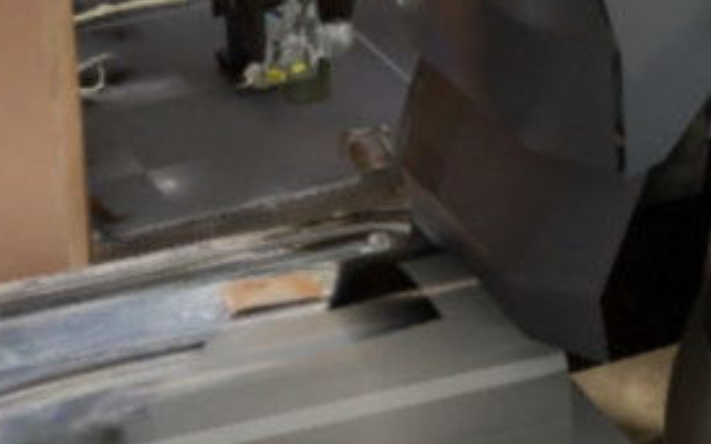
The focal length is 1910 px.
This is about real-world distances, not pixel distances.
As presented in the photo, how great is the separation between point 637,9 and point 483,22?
0.367 feet

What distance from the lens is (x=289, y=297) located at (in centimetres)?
117.9

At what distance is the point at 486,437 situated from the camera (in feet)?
3.805

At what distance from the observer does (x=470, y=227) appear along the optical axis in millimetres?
1167

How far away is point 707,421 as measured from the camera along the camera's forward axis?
134.0cm

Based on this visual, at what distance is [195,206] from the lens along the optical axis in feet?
5.433

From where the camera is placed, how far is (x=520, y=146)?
1122mm

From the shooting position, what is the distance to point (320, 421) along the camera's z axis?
1120mm

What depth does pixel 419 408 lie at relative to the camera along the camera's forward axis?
1.138 metres

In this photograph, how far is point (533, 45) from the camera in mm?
1040

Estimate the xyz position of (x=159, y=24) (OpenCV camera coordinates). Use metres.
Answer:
(-0.204, -0.206, 1.982)

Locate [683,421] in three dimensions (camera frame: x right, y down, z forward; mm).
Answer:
(233, 142, 1360)

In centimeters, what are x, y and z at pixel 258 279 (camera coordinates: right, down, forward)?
(-6.2, 3.6, 120.8)
